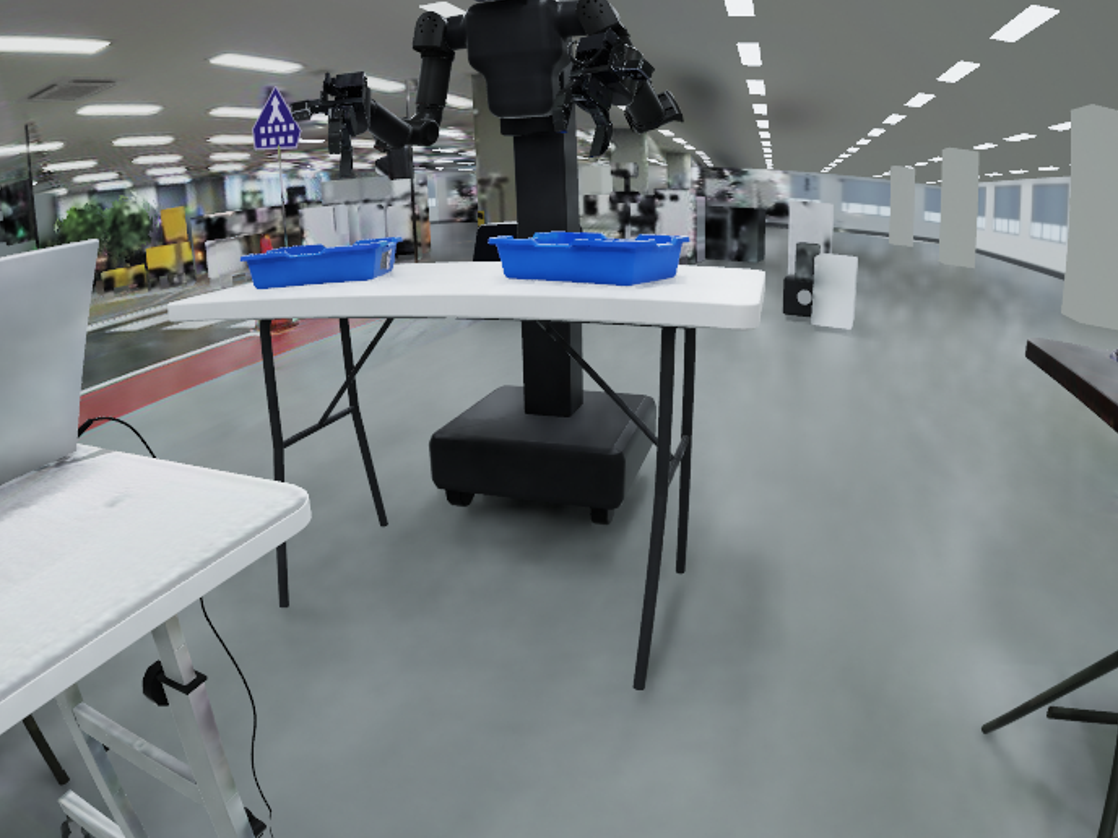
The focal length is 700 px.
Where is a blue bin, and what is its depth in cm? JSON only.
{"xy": [580, 255], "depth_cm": 113.3}
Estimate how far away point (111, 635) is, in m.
0.345
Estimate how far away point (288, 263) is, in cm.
138.4
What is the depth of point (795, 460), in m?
2.416
